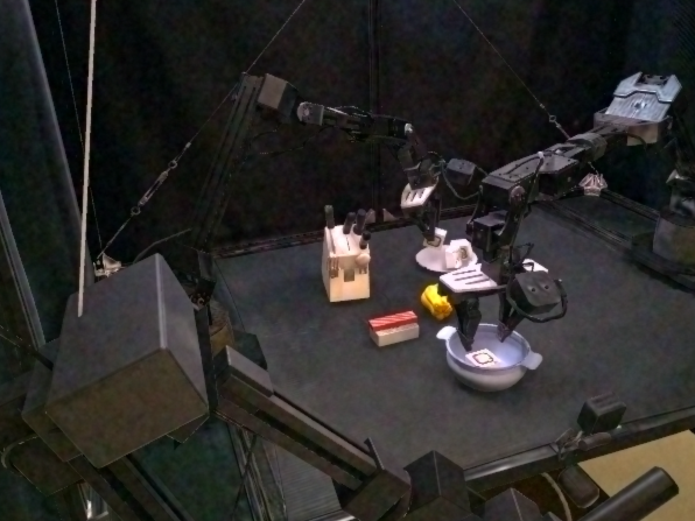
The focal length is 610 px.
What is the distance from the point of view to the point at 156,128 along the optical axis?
1.17 metres

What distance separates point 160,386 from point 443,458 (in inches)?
8.34

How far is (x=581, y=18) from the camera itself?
1387 millimetres

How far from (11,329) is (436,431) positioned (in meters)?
0.52

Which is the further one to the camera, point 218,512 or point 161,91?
point 161,91

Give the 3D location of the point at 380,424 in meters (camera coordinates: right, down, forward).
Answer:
(0.044, 0.217, 0.806)

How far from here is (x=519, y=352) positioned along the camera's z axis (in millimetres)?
900

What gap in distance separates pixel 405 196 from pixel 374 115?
17.8 centimetres

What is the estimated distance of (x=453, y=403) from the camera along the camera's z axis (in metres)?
0.84

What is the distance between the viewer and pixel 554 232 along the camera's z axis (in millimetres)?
1359

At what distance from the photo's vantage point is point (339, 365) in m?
0.93

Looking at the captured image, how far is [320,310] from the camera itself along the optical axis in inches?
42.72

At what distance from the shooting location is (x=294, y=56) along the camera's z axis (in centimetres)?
120.6

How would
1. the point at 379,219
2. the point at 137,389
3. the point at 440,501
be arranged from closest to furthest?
1. the point at 137,389
2. the point at 440,501
3. the point at 379,219

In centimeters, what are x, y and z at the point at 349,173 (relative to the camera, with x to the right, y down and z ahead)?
(0.4, -19.1, 134.3)

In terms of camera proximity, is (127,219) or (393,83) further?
(393,83)

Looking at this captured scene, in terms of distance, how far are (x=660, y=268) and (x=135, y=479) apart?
1.05 m

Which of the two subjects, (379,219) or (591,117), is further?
(591,117)

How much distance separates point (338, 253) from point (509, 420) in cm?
39.9

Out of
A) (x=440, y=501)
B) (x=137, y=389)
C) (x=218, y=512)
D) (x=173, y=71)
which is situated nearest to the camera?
(x=137, y=389)

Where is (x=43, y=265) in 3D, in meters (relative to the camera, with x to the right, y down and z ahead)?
(-0.419, 0.007, 0.853)

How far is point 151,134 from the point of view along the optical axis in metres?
1.17

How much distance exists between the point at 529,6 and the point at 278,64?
57.4cm
